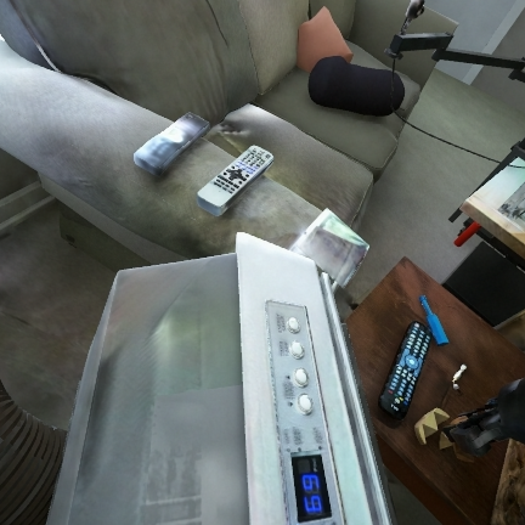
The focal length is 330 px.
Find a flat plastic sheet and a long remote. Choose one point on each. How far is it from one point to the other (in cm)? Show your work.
Flat plastic sheet: at (321, 242), depth ≈ 56.3 cm
Long remote: at (401, 385), depth ≈ 55.8 cm
Gap across the image ≈ 27.8 cm
Depth gap = 56.3 - 55.8 = 0.5 cm
Distance = sqrt(gap across the image^2 + depth gap^2) = sqrt(27.8^2 + 0.5^2) = 27.8 cm
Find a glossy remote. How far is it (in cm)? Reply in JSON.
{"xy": [175, 142], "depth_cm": 58.4}
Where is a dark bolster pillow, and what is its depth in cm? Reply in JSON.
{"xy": [329, 82], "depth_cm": 131.3}
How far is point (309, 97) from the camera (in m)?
1.426
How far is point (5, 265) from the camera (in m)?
1.117
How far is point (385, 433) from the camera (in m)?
0.532
